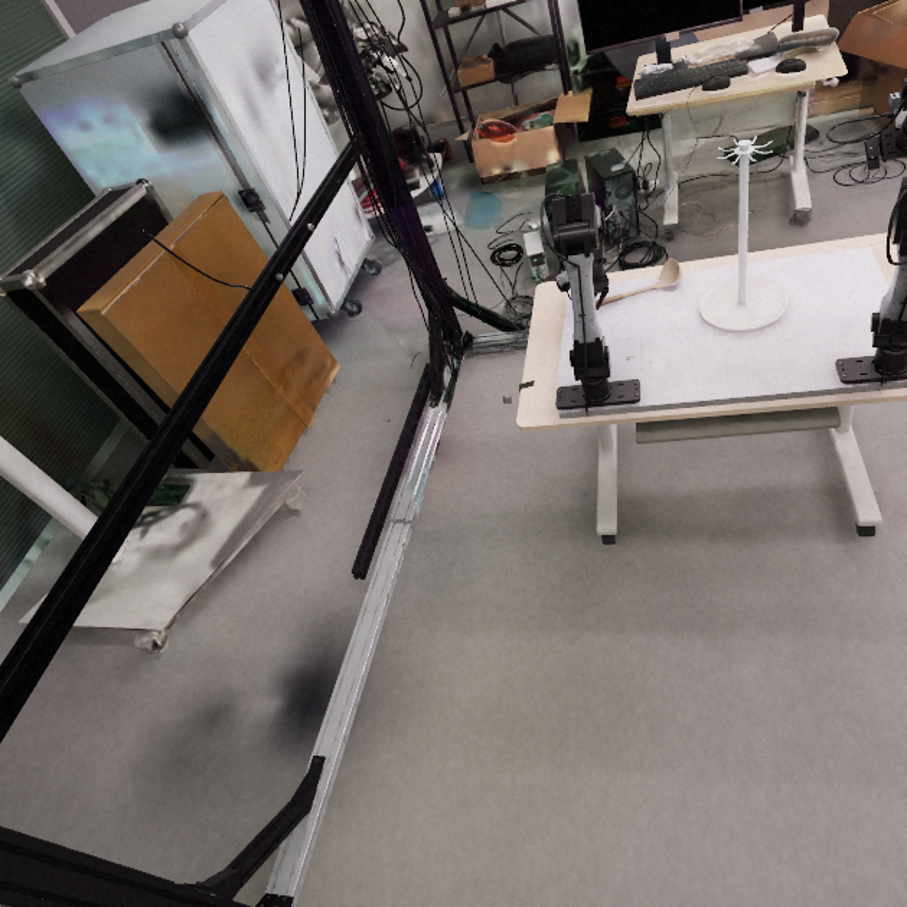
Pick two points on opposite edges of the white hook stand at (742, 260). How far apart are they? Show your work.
Actual size: about 44.9 cm
Edges: (742, 139), (742, 332)
Size in pixels = 332 - 139 = 193 px
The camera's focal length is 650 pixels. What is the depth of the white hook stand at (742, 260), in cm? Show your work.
Depth = focal length * actual size / size in pixels = 650 * 44.9 / 193 = 151.2 cm
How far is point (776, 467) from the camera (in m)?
2.043
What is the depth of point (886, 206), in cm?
280.6
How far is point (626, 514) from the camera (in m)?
2.069
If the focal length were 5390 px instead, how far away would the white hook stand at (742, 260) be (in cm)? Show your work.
Depth = focal length * actual size / size in pixels = 5390 * 44.9 / 193 = 1253.9 cm
